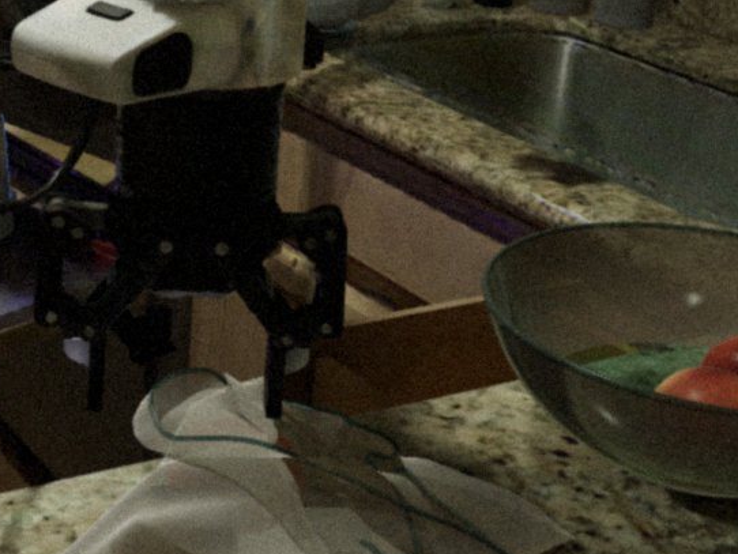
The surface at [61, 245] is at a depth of 30 in.
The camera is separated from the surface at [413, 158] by 65 in.
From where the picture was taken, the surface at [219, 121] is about 28 in away.
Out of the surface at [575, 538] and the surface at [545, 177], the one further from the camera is the surface at [545, 177].
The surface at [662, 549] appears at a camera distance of 37 in.
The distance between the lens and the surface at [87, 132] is 38 in.
